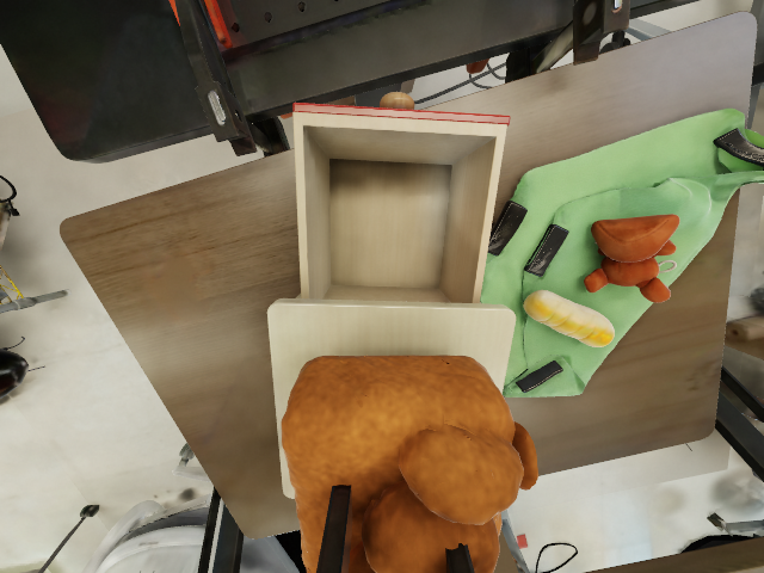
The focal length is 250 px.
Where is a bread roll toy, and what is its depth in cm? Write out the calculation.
Location: (577, 316)
Edge pixels: (525, 298), (613, 337)
Span in pixels = √((613 − 525)² + (337 − 298)²) = 96 px
Physical span ≈ 9.5 cm
Distance from the camera = focal length × physical span / span in pixels = 250 × 9.5 / 96 = 24.7 cm
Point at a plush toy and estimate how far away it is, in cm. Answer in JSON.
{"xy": [629, 262], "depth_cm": 22.0}
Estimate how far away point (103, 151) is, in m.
0.214
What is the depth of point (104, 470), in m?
1.201
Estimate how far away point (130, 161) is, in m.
0.867
